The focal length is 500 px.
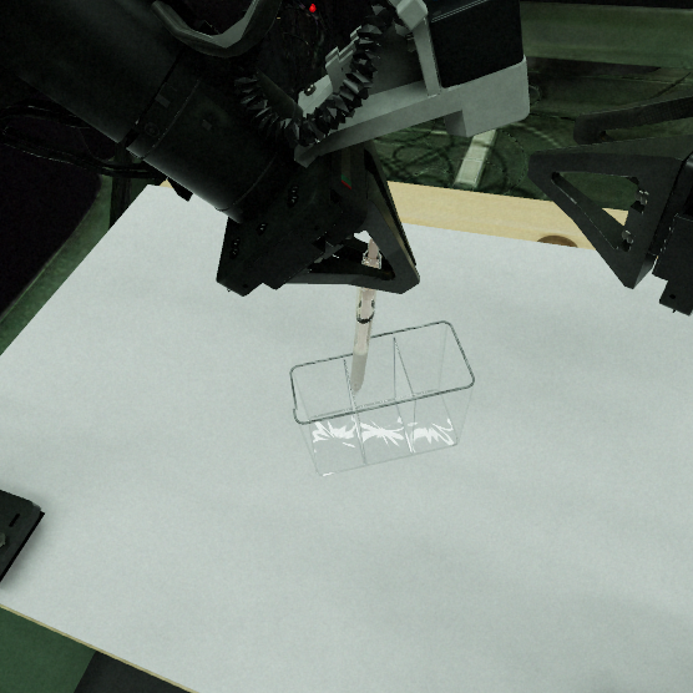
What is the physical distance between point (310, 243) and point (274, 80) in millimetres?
1662

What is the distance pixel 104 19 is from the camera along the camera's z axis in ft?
0.506

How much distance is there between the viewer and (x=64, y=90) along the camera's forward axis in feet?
0.546

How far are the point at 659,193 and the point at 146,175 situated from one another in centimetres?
22.2

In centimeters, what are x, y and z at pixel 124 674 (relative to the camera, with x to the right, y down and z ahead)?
(-23.6, 34.8, 53.1)

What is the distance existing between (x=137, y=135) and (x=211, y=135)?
0.089 feet

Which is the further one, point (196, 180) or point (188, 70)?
point (196, 180)

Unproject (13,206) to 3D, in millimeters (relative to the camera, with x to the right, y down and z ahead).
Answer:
(-969, -409, 1431)

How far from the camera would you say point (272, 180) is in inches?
7.79

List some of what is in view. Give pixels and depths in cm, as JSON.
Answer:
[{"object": "clear plastic pen holder", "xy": [420, 409], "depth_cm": 36.0}]

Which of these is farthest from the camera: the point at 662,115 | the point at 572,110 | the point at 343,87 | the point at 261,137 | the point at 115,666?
the point at 572,110

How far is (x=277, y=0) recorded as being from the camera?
0.153m

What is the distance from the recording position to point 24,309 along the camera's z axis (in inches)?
58.95

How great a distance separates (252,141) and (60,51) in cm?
6.6

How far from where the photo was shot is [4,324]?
1468 millimetres

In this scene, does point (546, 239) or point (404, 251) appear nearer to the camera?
point (404, 251)

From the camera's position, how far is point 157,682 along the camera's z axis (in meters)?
0.524

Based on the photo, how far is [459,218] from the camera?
0.624 meters
